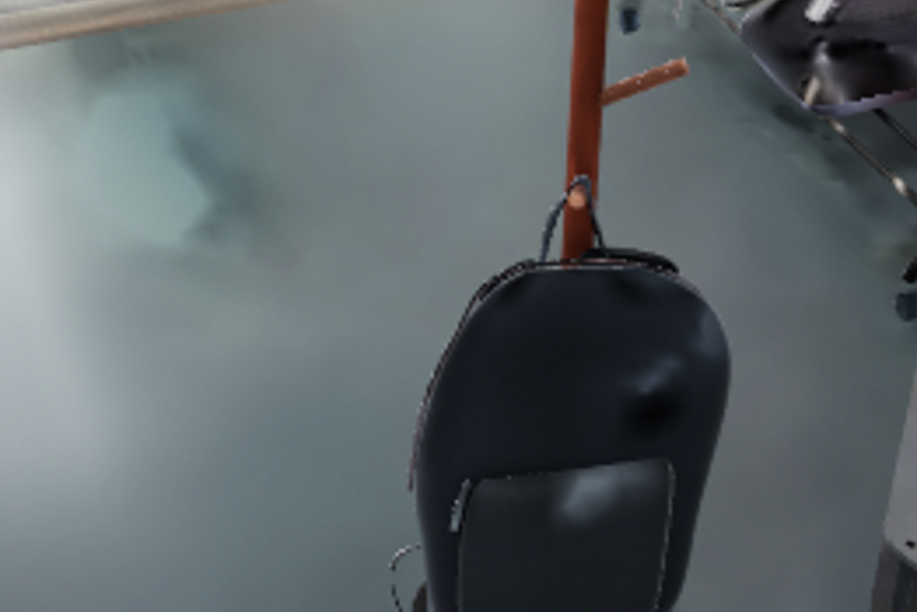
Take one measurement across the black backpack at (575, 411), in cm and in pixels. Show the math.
Actual size ~ 31.1 cm
Edge pixels: (430, 376), (717, 445)
Size in the image = sqrt((717 - 430)**2 + (445 - 376)**2) = 295 px
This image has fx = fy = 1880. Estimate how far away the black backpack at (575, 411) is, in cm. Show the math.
Distance from the camera = focal length * actual size / size in the image = 1880 * 31.1 / 295 = 198.2 cm
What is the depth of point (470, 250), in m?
3.154
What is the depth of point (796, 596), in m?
2.514
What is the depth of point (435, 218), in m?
3.228
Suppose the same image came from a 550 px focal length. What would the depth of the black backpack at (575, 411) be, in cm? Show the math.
Distance from the camera = focal length * actual size / size in the image = 550 * 31.1 / 295 = 58.0 cm
